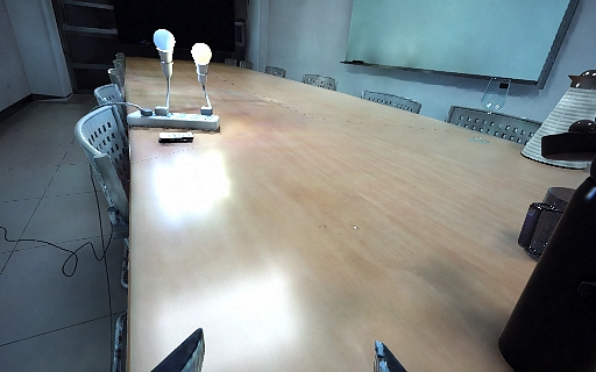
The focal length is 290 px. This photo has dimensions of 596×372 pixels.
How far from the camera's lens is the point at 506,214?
555mm

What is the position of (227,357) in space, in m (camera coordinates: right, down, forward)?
(-0.062, 0.151, 0.254)

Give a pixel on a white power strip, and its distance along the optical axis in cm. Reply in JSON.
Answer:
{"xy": [193, 120], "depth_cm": 89.7}

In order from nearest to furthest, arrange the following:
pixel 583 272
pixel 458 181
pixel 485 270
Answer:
1. pixel 583 272
2. pixel 485 270
3. pixel 458 181

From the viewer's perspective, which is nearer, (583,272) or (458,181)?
(583,272)

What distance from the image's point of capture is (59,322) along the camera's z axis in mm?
1088

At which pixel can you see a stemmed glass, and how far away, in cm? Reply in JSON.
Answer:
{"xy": [498, 94], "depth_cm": 99.4}

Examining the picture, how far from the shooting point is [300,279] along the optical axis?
34.9 centimetres

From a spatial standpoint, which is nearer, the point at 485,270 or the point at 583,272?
the point at 583,272

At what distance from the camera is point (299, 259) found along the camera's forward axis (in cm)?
38.3

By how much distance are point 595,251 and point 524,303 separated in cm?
7.9

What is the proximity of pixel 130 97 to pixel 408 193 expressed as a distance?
4.296 ft

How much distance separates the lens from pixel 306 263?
377 millimetres

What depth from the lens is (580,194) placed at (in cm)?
21.7

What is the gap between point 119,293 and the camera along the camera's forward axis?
48.59 inches

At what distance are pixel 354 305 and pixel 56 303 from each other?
1374mm

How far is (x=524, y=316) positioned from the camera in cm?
25.5

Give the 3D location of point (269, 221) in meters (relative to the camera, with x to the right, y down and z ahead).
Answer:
(-0.046, 0.057, 0.462)

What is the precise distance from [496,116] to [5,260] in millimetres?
2364
